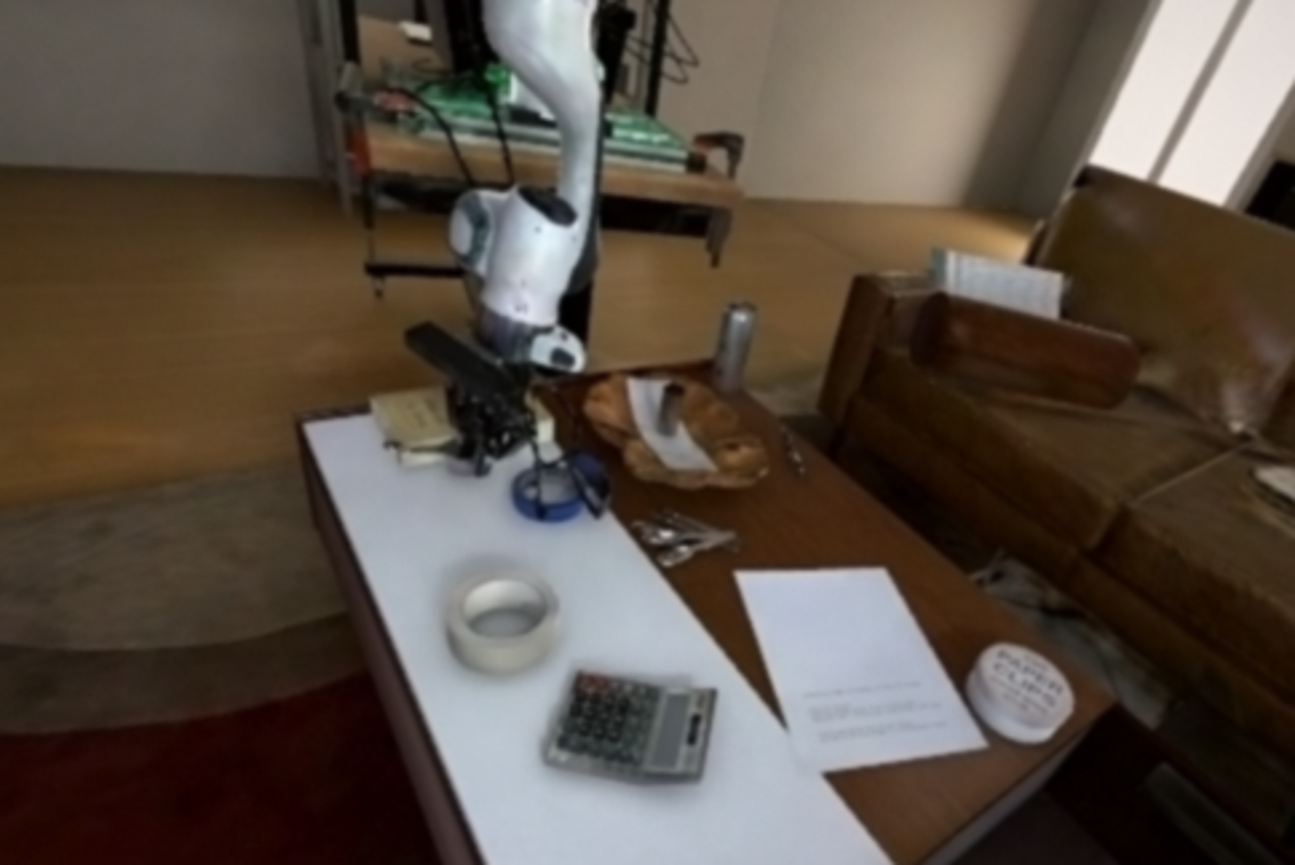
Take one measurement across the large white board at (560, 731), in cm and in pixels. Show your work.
Physical size: about 29.3 cm
Edge pixels: (447, 779), (730, 661)
Apparent size = sqrt((730 - 447)^2 + (779 - 661)^2) = 307 px
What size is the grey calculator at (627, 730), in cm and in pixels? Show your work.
Physical size: about 14.2 cm
Edge pixels: (557, 720), (708, 742)
Apparent size = sqrt((708 - 557)^2 + (742 - 720)^2) = 153 px
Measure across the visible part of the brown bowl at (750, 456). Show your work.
Physical size: about 23.9 cm
Edge pixels: (596, 429), (751, 429)
Apparent size = 751 - 596 = 155 px
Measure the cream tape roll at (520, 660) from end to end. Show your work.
Physical size: about 10.5 cm
Edge pixels: (446, 622), (558, 622)
Apparent size = 558 - 446 = 112 px
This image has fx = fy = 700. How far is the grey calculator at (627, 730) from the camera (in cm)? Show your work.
Depth = focal length * physical size / apparent size = 700 * 14.2 / 153 = 65.0 cm
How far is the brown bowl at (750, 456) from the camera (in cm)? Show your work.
Depth = focal length * physical size / apparent size = 700 * 23.9 / 155 = 107.9 cm
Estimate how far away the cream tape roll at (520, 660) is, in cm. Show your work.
Depth = focal length * physical size / apparent size = 700 * 10.5 / 112 = 65.6 cm
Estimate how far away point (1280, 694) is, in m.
1.128
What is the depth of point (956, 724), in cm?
75.6
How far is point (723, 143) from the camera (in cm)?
128.2
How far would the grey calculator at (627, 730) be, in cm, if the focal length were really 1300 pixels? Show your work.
Depth = focal length * physical size / apparent size = 1300 * 14.2 / 153 = 120.7 cm
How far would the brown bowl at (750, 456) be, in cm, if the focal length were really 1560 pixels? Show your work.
Depth = focal length * physical size / apparent size = 1560 * 23.9 / 155 = 240.5 cm
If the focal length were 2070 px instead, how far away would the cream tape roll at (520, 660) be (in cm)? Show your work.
Depth = focal length * physical size / apparent size = 2070 * 10.5 / 112 = 194.1 cm
